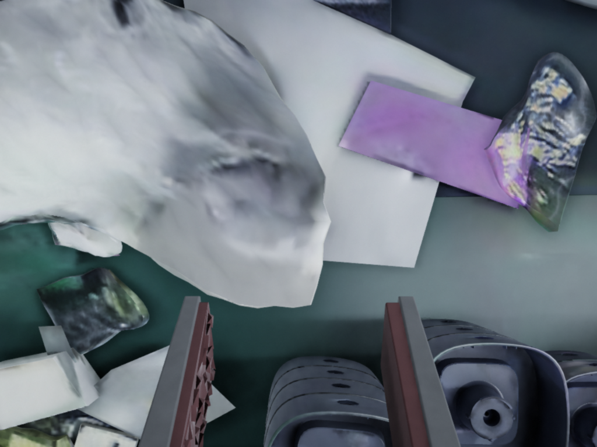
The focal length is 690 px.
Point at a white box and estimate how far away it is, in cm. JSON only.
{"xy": [41, 380], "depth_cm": 44.0}
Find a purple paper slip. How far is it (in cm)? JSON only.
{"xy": [442, 142], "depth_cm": 49.8}
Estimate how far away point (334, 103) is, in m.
0.500
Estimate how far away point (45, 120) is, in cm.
41.9
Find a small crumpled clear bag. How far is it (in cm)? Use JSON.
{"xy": [558, 137], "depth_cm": 50.3}
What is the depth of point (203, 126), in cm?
43.7
